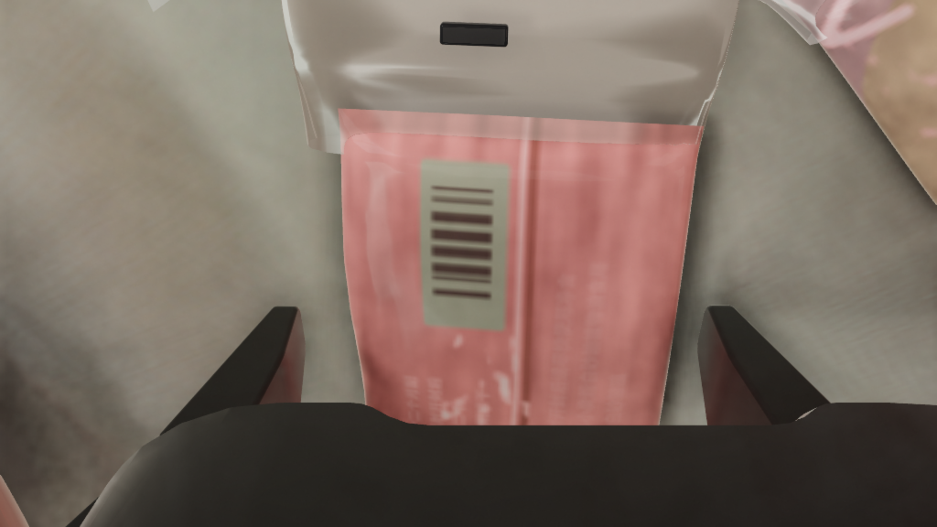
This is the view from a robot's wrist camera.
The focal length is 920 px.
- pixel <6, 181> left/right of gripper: left
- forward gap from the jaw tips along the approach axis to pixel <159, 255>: 2 cm
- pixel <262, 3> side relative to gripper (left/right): left
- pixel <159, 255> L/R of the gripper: left
